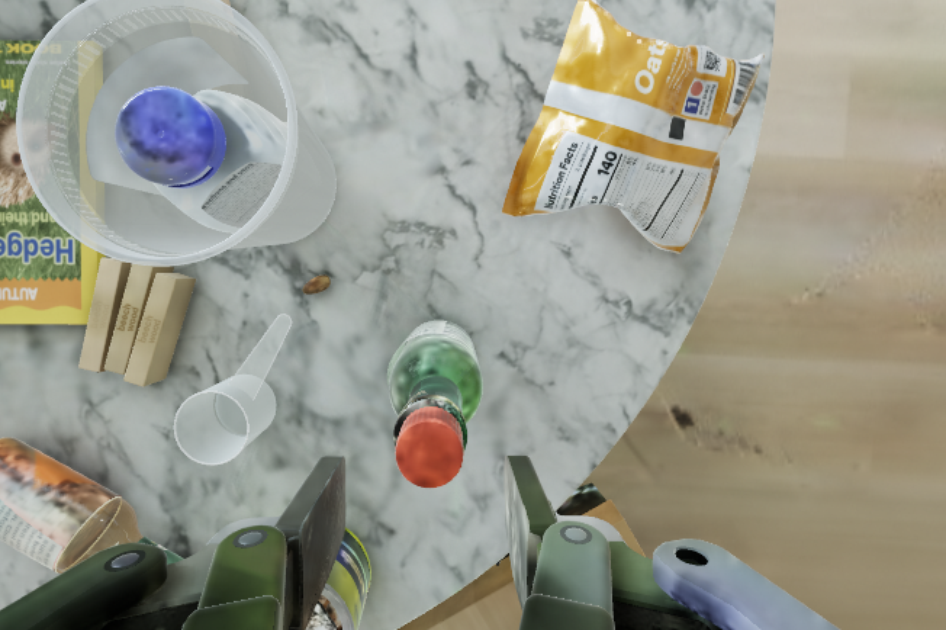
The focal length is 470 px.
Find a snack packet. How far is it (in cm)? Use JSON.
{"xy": [671, 112], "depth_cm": 25.5}
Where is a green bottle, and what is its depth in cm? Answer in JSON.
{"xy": [433, 372], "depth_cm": 22.4}
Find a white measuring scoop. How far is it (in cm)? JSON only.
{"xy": [203, 423], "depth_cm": 32.2}
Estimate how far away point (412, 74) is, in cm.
33.2
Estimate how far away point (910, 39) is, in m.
1.064
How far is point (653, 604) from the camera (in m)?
0.077
